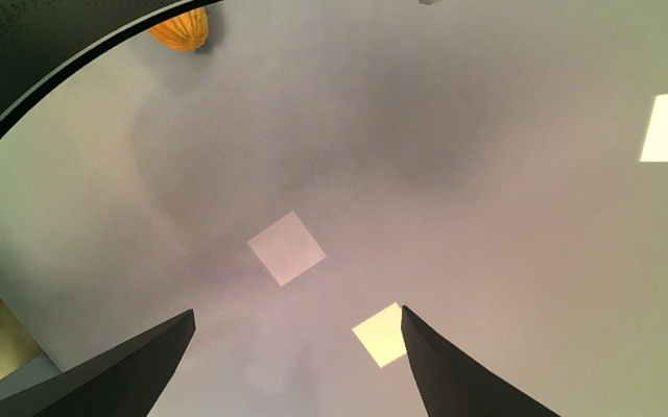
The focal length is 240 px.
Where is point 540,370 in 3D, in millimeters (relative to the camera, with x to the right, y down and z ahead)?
(232, 183, 272)

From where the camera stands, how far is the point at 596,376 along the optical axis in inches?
10.71

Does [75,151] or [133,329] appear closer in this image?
[75,151]

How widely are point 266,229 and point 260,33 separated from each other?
184 mm

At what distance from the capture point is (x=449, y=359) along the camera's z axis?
67 mm

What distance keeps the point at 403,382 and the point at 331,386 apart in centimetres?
8.3

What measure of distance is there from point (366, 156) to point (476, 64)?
0.422 feet

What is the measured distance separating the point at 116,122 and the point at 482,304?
16.46 inches

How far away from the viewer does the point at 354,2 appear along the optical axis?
0.706 feet

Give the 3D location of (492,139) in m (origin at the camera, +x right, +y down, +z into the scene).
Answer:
(0.152, -0.067, 0.232)

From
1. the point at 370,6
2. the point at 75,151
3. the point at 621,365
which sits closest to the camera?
the point at 370,6

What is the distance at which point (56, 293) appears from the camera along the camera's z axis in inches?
10.56

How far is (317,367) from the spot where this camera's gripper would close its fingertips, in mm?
223

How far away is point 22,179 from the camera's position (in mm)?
248

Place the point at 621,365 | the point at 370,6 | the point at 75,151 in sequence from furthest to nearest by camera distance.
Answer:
the point at 621,365 → the point at 75,151 → the point at 370,6

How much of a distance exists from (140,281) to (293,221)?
0.18m

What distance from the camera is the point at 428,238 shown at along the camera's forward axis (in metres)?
0.25

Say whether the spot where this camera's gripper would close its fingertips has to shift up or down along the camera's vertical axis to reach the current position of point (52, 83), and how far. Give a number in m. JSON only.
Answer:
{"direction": "up", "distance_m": 0.053}

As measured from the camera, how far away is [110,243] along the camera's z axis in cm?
25.7

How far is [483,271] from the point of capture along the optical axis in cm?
25.4

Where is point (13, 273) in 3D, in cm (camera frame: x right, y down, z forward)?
(-35.2, 7.2, 26.5)

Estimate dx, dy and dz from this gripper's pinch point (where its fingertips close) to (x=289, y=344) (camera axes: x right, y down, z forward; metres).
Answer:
(-0.035, 0.106, 0.174)

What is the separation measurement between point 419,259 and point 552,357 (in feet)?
0.63

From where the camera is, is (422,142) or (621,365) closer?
(422,142)

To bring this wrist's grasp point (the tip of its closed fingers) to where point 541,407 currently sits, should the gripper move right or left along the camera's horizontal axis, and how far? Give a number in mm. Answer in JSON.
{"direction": "right", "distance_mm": 59}

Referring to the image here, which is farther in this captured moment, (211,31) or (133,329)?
(133,329)

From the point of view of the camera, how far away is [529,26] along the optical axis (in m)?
0.21
